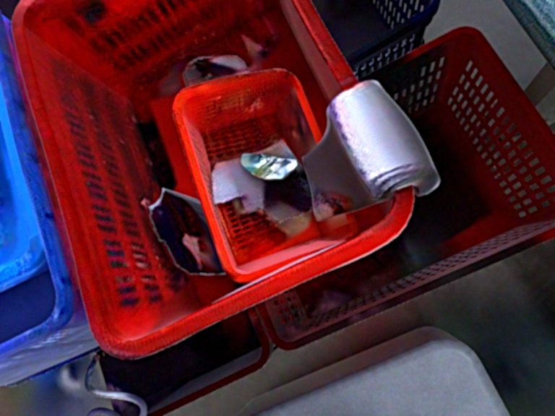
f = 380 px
closer to viewer the surface at (462,54) vs the surface at (62,113): surface at (62,113)
the surface at (392,391) distance to camera (mm): 652
camera depth of the surface at (407,365) (mm): 654
the surface at (20,194) camera range (mm): 604
camera depth of the surface at (189,39) (mm): 818
